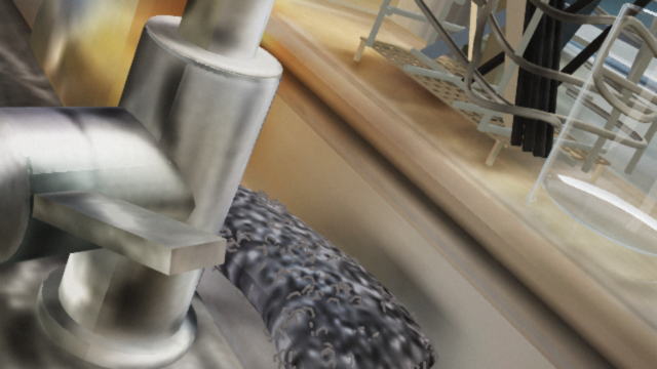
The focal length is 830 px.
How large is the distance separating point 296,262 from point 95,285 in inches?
3.72

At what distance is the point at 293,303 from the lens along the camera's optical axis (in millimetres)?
310

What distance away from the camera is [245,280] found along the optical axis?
32.3 centimetres

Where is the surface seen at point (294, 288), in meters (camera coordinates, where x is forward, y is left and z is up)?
(0.318, 0.013, -0.040)

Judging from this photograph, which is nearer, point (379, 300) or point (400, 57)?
point (379, 300)

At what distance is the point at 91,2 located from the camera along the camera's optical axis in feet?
1.342

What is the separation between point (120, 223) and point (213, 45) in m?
0.069

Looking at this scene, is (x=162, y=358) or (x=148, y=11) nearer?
(x=162, y=358)

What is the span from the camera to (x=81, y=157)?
0.717 feet

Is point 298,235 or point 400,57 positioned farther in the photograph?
point 400,57

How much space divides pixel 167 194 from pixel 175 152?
0.041 feet

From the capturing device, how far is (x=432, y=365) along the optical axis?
32.8cm

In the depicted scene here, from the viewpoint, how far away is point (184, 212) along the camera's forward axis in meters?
0.250

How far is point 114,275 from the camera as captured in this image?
0.259m

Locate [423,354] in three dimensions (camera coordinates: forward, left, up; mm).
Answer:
(324, -37, -66)

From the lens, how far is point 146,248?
0.183 metres

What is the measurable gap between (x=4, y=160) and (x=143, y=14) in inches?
7.33
